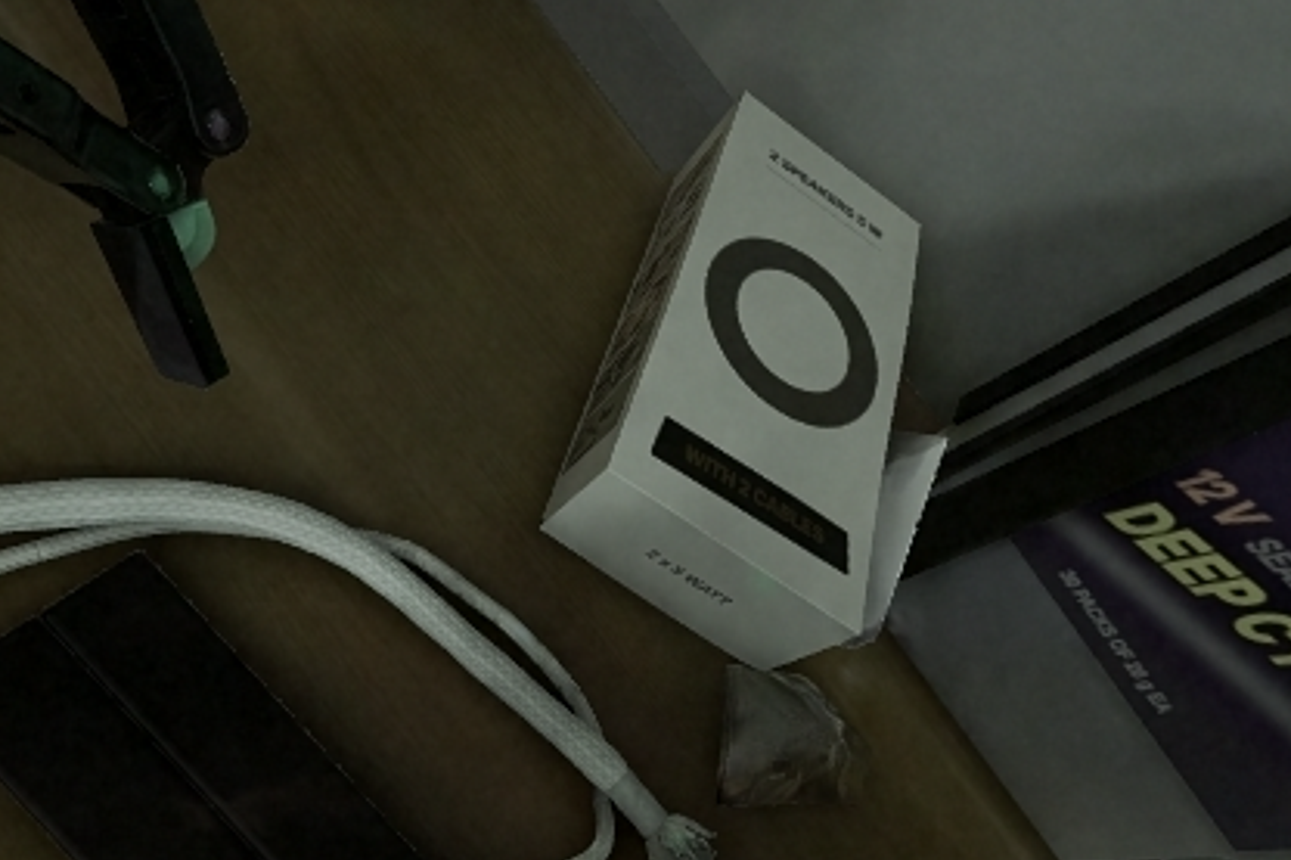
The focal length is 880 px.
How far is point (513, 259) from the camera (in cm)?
38.3
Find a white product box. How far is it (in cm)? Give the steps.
Pixel: (749, 343)
Opposite edges: (617, 327), (943, 454)
Size in the image = √((943 - 617)² + (454 - 327)²) = 350 px
True size ≈ 14.0 cm
Depth = focal length · true size / size in the image = 880 · 14.0 / 350 = 35.2 cm
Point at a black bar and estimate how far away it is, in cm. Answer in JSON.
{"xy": [218, 787], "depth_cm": 24.1}
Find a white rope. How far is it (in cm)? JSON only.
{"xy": [671, 836], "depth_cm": 28.3}
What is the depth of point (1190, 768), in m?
0.334
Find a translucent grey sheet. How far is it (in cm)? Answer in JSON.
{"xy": [619, 48], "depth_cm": 46.8}
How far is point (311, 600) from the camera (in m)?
0.288
